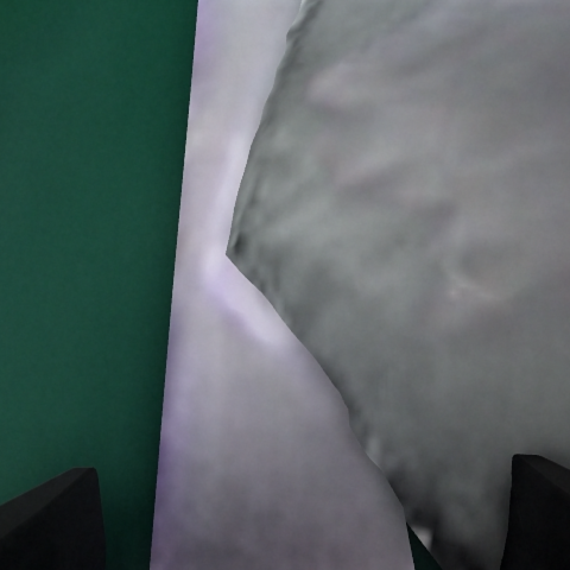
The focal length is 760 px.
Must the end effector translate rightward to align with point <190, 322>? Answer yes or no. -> no
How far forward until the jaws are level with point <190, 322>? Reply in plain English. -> 22 mm ahead.
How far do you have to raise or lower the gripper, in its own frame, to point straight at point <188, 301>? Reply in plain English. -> Jog 17 mm up.
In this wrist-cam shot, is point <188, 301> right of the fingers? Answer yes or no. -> no
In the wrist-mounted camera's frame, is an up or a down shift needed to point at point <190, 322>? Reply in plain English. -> Up, in the image.
